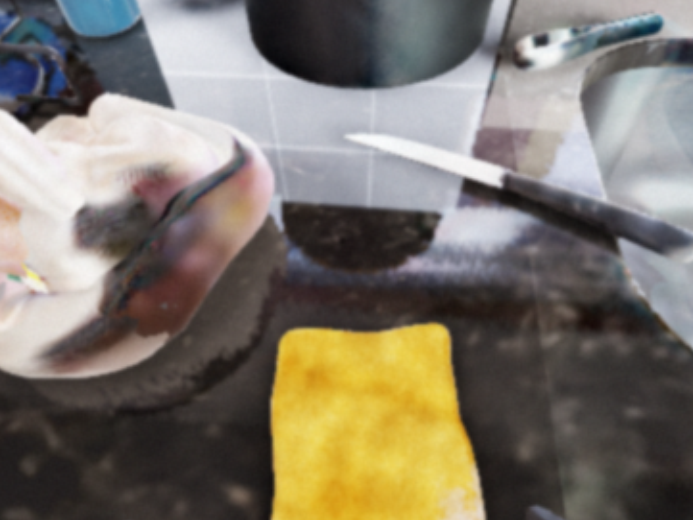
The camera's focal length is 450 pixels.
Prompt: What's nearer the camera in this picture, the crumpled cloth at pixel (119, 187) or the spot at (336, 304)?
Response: The crumpled cloth at pixel (119, 187) is closest.

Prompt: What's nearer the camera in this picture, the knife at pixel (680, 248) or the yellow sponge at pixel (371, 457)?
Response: The yellow sponge is closest.

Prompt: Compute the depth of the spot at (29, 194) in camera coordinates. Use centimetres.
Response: Close to 15.5 centimetres.

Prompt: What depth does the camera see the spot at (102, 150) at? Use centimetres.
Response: That's 18.4 centimetres.

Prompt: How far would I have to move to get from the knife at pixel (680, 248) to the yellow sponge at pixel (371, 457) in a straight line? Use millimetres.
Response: Estimated: 180 millimetres.

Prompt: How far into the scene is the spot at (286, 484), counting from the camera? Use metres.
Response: It's about 0.152 metres away.

